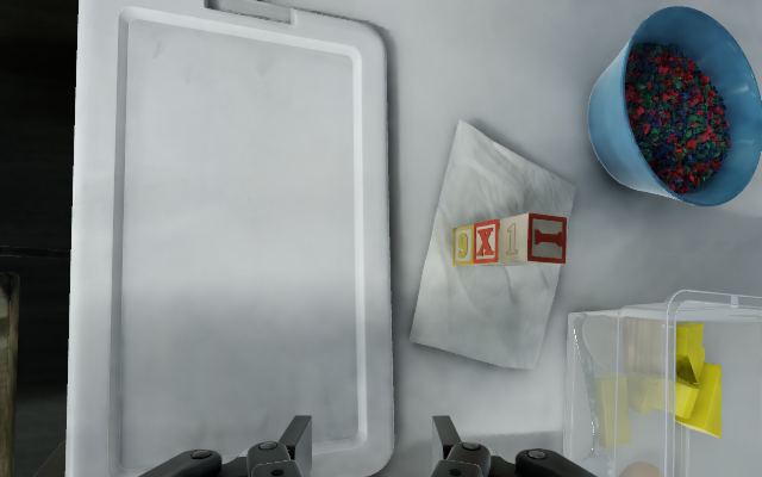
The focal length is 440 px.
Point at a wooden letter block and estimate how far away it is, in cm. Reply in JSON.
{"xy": [548, 239], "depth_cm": 27.6}
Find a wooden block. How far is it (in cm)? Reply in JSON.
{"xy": [466, 240], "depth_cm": 33.6}
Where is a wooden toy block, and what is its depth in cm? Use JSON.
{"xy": [489, 241], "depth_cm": 30.8}
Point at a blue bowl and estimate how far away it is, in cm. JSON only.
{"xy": [613, 122], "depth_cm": 37.1}
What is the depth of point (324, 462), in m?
0.30
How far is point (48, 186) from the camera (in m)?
1.16
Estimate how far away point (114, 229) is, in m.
0.27
